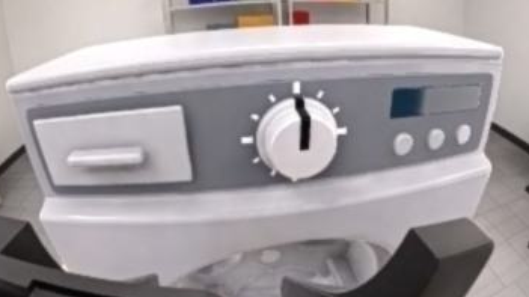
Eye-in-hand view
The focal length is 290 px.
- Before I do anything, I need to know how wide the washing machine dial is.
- About 4.5 centimetres
